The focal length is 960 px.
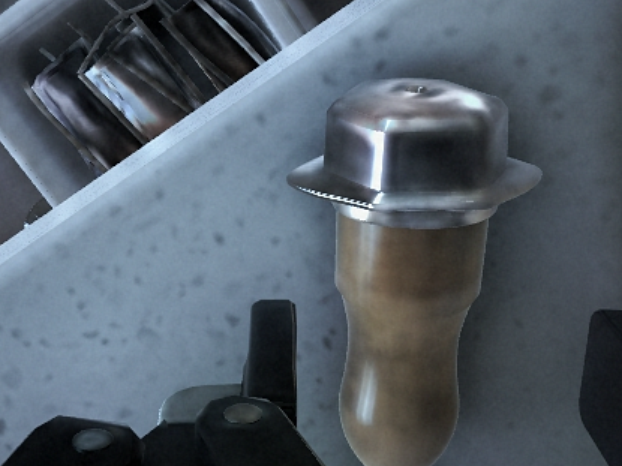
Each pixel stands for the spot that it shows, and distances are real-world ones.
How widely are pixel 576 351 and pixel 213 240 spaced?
0.084 meters

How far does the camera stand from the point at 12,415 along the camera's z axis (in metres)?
0.218

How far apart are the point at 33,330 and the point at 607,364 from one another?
12.2 centimetres

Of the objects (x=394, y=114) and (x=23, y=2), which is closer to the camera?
(x=394, y=114)

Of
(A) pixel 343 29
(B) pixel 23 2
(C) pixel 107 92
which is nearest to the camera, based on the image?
(A) pixel 343 29

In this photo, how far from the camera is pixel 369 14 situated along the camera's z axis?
193 millimetres

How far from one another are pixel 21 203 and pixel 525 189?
0.771ft

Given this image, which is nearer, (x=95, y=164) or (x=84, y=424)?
(x=84, y=424)

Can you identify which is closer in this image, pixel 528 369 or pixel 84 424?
pixel 84 424

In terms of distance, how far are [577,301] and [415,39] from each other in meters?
0.068

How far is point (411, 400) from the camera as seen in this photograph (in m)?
0.190

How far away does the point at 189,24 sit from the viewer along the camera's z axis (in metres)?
0.319

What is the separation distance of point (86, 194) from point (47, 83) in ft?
0.363

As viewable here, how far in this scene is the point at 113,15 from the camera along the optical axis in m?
0.337

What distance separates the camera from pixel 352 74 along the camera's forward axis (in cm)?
19.5

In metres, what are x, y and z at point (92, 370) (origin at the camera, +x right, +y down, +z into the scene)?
(-0.049, 0.031, 0.215)

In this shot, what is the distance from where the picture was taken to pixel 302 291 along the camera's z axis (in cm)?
21.0

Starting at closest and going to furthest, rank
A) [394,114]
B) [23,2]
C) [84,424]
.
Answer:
[84,424]
[394,114]
[23,2]

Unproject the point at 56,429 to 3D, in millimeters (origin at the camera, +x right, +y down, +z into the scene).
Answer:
(-31, 24, 117)

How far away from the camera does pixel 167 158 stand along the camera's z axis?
200 millimetres

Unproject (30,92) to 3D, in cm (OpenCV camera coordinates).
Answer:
(-9.3, -4.7, 31.5)

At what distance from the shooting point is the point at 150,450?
12.3 cm
